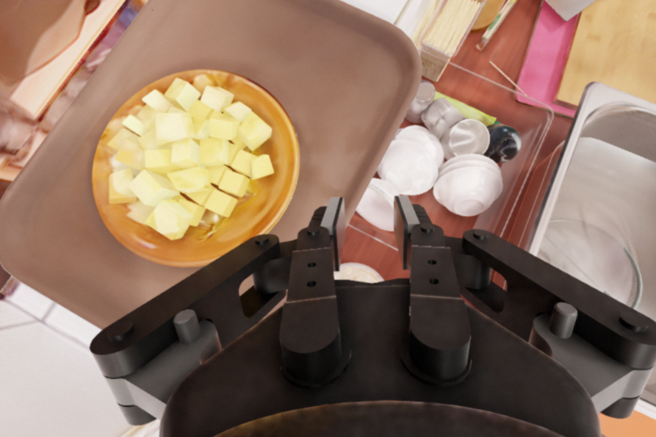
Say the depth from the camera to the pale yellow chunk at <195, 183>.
Approximately 27.1 cm.
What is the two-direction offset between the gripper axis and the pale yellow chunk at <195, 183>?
You'd move 15.5 cm left and 2.0 cm down.
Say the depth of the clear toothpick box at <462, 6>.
Approximately 45.1 cm.
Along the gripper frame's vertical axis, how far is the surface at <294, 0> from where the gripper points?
Move 15.1 cm up.
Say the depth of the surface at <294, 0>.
Approximately 34.7 cm.
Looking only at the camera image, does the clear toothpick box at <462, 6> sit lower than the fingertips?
No.
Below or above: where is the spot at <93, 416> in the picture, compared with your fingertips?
The spot at <93, 416> appears below the fingertips in the picture.
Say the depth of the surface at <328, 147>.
Approximately 31.9 cm.
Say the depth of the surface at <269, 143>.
Approximately 30.6 cm.
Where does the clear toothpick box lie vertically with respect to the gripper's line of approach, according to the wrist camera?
A correction of 16.8 cm up.
